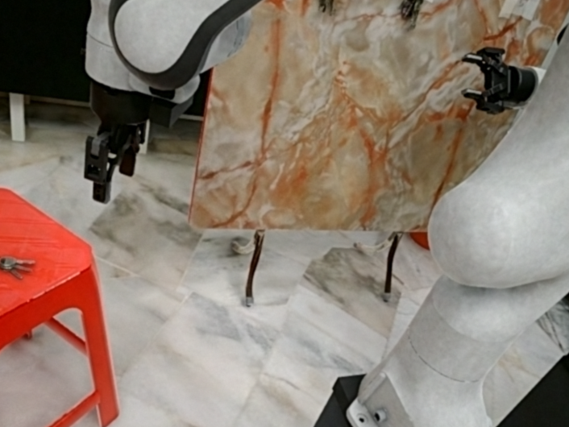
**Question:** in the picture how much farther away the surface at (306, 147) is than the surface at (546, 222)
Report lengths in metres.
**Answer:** 0.82m

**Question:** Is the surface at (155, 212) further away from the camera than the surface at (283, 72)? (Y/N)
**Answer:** Y

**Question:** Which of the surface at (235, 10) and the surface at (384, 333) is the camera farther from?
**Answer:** the surface at (384, 333)

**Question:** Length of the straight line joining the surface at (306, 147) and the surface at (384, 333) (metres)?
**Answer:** 0.64m

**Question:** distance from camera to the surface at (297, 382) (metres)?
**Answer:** 1.25m

